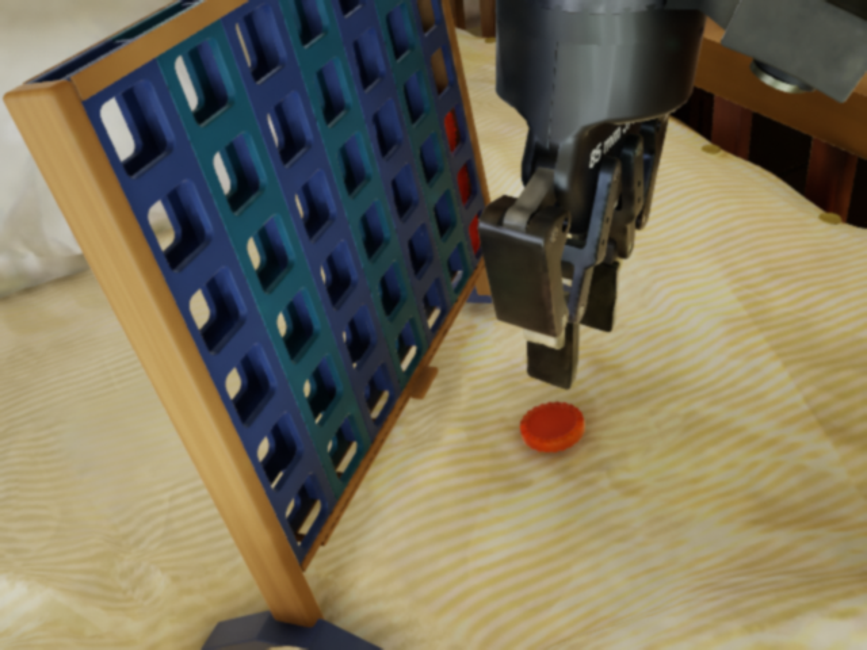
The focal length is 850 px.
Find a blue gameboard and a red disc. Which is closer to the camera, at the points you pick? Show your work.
Blue gameboard: pixel (347, 75), depth ≈ 34.5 cm
Red disc: pixel (543, 432), depth ≈ 42.0 cm
Compare the depths: 34.5 < 42.0
Closer: blue gameboard
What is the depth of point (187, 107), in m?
0.260
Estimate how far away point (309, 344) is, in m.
0.328
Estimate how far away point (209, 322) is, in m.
0.294
